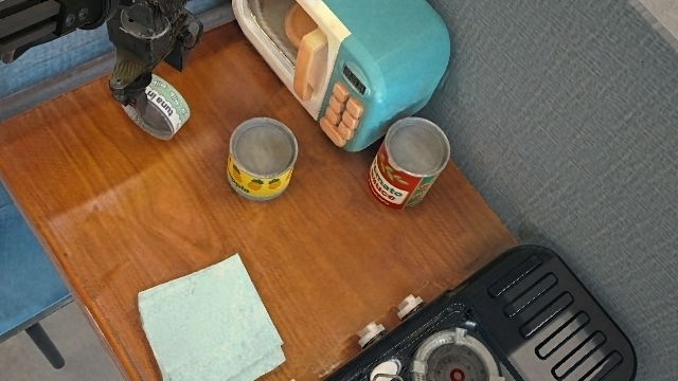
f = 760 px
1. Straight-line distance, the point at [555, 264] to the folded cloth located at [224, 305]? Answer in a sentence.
As the crow flies, the point at [555, 264] to the folded cloth located at [224, 305] is 32.8 cm.
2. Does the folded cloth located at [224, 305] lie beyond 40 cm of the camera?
Yes
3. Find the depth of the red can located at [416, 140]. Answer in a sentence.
The distance between the lens and the red can located at [416, 140] is 74.7 cm.
